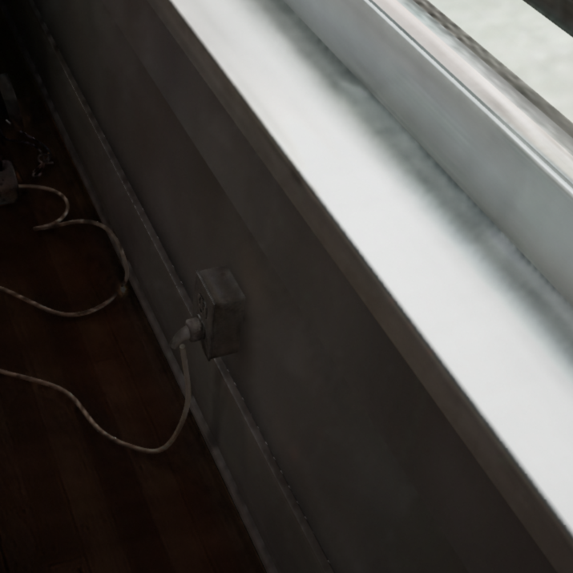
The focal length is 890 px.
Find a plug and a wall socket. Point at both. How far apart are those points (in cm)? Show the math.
Plug: at (191, 333), depth ≈ 115.6 cm
Wall socket: at (227, 304), depth ≈ 111.2 cm
Gap across the image ≈ 6.0 cm
Depth gap = 115.6 - 111.2 = 4.4 cm
Total distance = √(gap across the image² + depth gap²) = √(6.0² + 4.4²) = 7.4 cm
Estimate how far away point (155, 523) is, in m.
1.257
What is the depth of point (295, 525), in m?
1.096
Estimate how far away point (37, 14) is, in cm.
193.8
